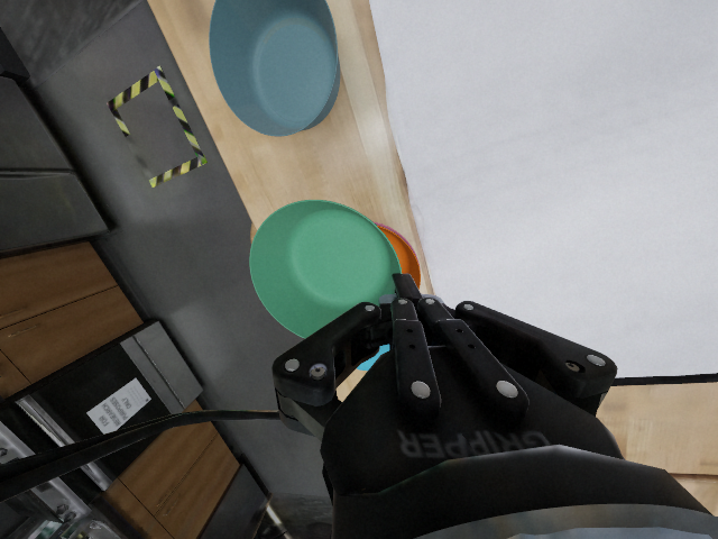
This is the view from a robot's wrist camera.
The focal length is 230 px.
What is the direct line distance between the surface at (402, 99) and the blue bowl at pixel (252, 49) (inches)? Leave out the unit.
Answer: 6.3
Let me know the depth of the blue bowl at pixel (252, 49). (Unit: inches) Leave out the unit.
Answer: 9.3
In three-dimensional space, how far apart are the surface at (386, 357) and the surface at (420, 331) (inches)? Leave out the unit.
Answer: 0.7
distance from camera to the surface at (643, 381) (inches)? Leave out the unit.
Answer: 11.3
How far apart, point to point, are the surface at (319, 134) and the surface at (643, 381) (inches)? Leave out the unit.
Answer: 19.3
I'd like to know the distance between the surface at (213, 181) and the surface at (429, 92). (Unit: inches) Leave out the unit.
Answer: 61.5
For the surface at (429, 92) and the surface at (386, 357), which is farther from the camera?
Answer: surface at (429, 92)
